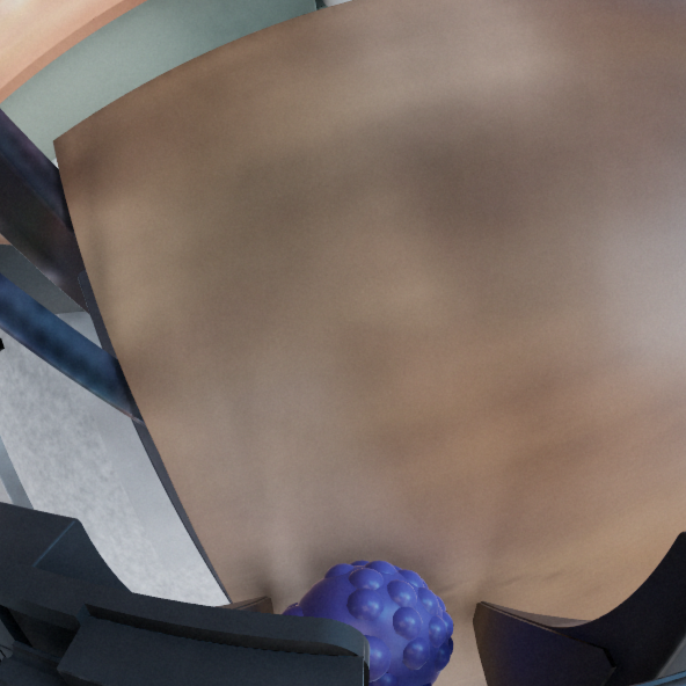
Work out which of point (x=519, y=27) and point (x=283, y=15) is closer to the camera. point (x=519, y=27)
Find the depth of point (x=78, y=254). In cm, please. 14.4
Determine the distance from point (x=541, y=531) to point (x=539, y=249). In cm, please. 9.4
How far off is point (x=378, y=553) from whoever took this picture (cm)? 13.8
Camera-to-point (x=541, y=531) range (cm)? 13.4
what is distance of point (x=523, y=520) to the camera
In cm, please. 13.4
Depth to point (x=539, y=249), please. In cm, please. 12.5
